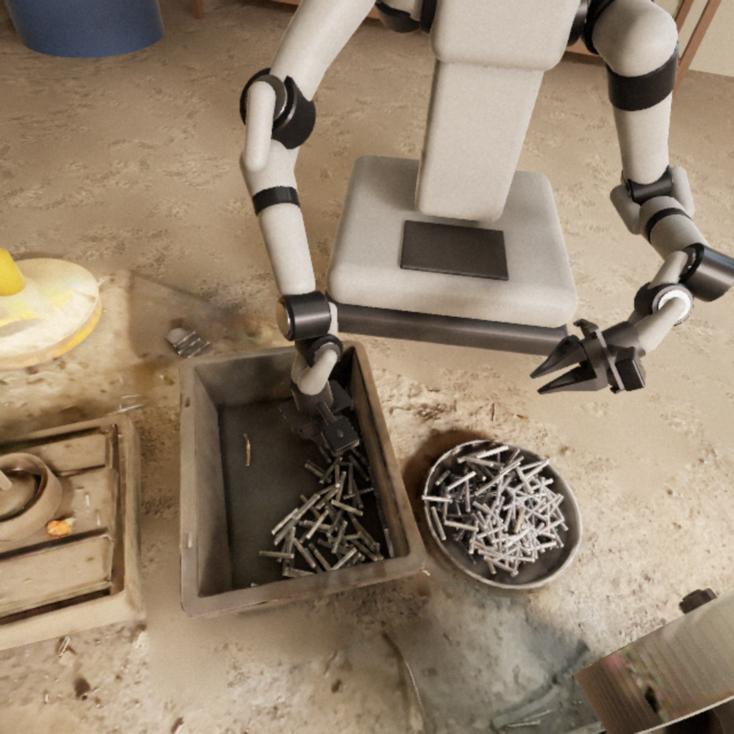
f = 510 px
Distance of the surface at [348, 536] from the lens? No need to be exact. -> 0.80 m
Tell me how far it is between the surface at [186, 93] and the surface at [373, 608]. No need to be exact. -> 1.82 m
Depth check: which is nearer the camera, the surface at [186, 93] or the surface at [321, 603]? -> The surface at [321, 603]
Tell me whether the surface at [251, 223] is closer to the camera than the surface at [373, 608]. (yes/no) -> No
Which is farther away in this picture, the surface at [77, 633] or the surface at [602, 298]? -> The surface at [602, 298]
